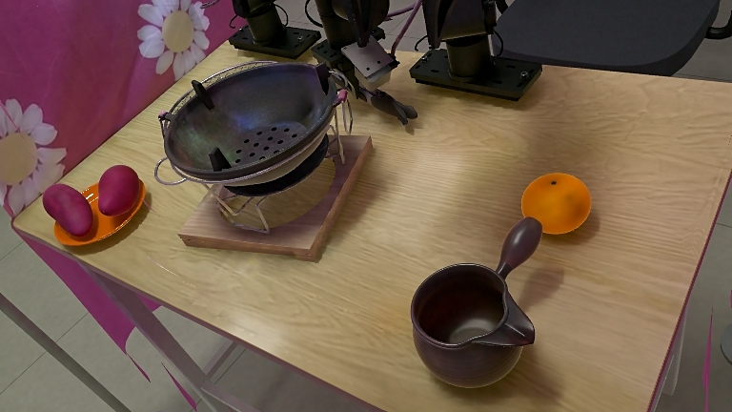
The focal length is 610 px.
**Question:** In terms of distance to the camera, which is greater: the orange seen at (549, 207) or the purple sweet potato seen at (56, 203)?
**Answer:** The purple sweet potato.

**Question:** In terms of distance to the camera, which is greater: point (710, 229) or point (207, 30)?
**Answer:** Point (207, 30).

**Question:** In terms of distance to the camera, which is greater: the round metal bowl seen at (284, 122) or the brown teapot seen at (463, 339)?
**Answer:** The round metal bowl.

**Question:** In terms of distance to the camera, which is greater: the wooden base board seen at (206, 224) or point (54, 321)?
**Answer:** Point (54, 321).

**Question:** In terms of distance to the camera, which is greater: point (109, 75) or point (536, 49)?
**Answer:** Point (536, 49).

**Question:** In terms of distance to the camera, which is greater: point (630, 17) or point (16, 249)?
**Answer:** Point (16, 249).

